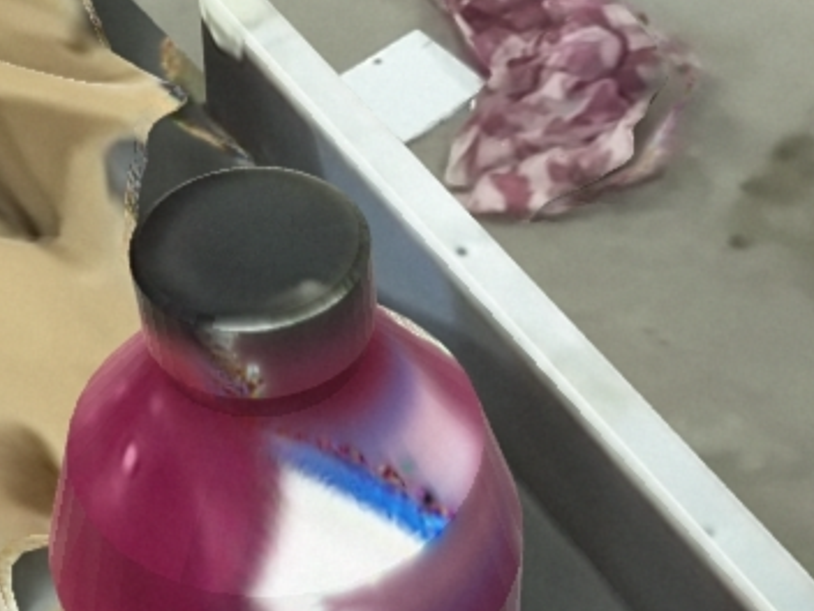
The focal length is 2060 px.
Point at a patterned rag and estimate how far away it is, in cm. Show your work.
Pixel: (553, 144)
Edges: (483, 86), (665, 81)
Size in the image = √((665 - 483)² + (86 - 81)²) = 182 px
True size ≈ 15.8 cm
Depth = focal length × true size / size in the image = 2060 × 15.8 / 182 = 178.8 cm
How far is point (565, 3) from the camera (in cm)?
180.1
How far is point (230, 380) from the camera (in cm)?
31.8
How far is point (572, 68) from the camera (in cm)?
175.9
